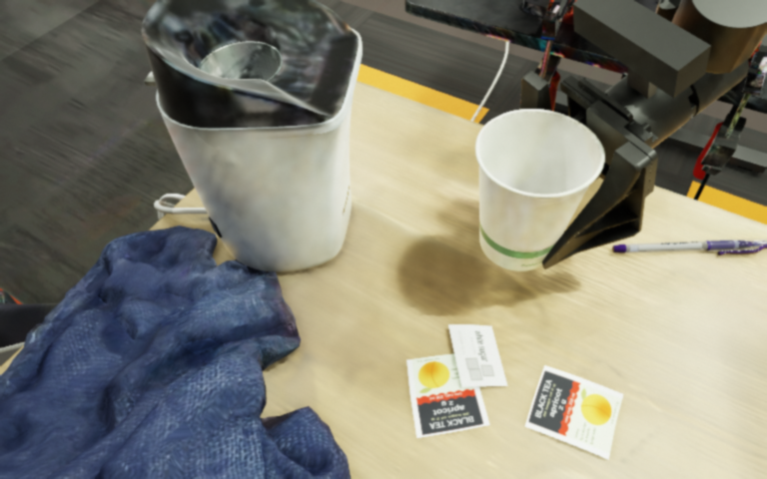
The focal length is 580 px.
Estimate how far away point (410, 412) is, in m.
0.461
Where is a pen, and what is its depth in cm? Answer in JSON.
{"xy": [690, 247], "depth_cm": 54.0}
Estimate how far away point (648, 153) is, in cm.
37.5
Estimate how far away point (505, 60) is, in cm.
194.8
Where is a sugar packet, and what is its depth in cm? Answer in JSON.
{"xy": [478, 365], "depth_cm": 47.7}
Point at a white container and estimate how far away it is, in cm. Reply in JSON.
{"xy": [236, 92], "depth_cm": 37.8}
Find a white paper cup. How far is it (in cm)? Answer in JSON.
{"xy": [537, 192], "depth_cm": 48.5}
